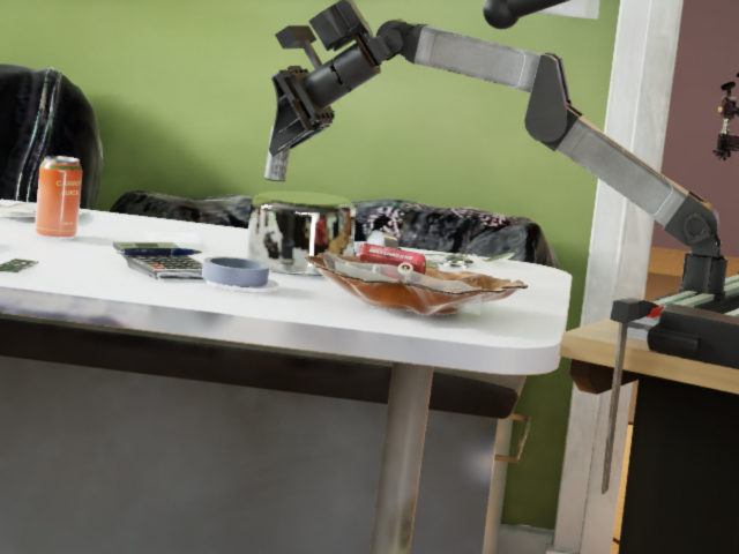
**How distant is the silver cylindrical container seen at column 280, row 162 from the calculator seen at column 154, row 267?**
~0.28 metres

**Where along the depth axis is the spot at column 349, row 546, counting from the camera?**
About 3.84 metres.

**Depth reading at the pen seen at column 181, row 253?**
That's 3.26 metres.

